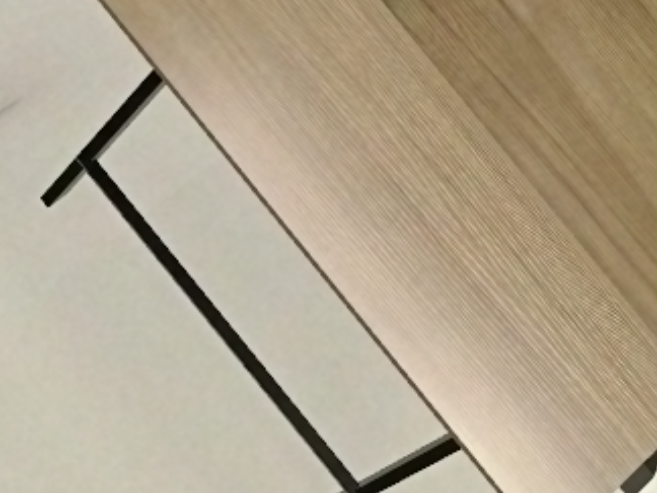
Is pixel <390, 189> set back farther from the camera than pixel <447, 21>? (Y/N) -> N.
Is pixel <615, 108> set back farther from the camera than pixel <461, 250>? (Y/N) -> Y.
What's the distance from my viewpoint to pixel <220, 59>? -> 110.1 cm.
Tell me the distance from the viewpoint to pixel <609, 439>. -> 112.5 cm.
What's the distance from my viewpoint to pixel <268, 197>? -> 109.1 cm.
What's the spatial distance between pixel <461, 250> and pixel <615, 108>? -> 31.0 cm.
